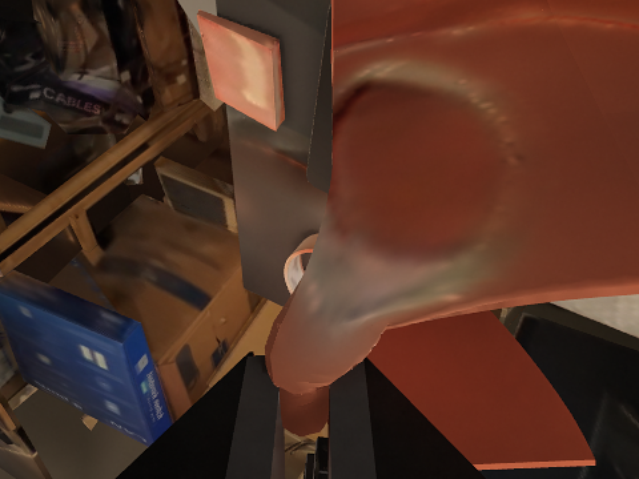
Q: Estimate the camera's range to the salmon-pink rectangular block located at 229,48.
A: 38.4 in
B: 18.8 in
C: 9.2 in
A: B
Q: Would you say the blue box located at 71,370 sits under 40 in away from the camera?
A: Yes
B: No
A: B
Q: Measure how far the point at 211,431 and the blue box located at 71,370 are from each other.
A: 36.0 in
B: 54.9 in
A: B
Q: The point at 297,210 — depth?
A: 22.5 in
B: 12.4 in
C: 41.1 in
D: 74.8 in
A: A
